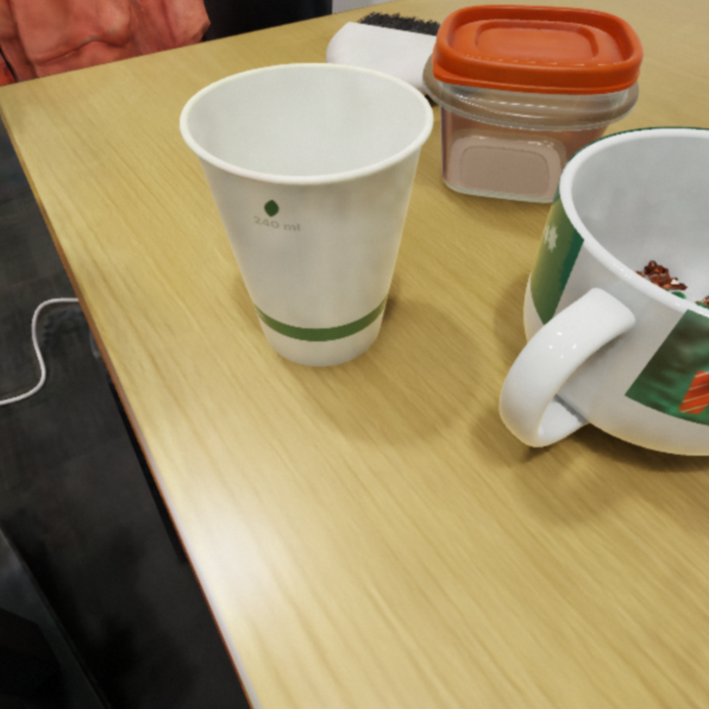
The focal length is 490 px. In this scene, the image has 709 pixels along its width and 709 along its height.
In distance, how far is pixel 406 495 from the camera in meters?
0.198

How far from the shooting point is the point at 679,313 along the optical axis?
0.140 meters

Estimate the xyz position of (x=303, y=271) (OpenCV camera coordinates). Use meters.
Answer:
(-0.019, -0.031, 0.182)

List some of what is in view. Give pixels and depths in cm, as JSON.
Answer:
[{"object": "white cup", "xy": [315, 196], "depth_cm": 15.3}, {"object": "red lid", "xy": [518, 37], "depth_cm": 29.5}]

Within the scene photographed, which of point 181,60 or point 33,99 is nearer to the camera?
point 33,99

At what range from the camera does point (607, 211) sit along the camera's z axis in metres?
0.227

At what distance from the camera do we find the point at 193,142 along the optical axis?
0.159 metres

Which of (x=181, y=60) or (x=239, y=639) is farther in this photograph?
(x=181, y=60)

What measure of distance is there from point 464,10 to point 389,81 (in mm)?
174

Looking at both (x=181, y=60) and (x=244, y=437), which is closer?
(x=244, y=437)

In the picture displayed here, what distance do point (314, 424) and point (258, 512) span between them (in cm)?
4.4

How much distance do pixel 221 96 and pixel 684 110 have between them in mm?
409

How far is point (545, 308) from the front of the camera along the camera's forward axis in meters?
0.189

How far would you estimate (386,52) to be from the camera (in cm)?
43.1

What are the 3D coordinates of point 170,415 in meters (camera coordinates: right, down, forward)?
(-0.083, 0.027, 0.221)

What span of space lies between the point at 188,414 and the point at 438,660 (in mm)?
138

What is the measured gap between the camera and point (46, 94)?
17.00 inches

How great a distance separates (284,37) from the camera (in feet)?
1.707
